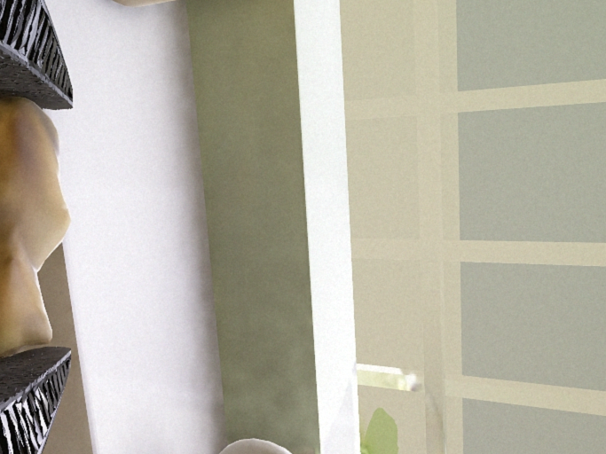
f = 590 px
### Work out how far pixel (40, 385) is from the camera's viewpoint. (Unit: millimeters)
Approximately 152 mm.

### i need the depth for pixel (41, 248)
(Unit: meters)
The camera is 0.176 m from pixel (41, 248).

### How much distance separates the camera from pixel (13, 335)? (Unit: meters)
0.167 m, roughly.

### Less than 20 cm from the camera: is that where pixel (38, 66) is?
Yes.

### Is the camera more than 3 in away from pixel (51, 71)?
Yes.

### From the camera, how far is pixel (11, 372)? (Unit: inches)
Approximately 6.1 in.

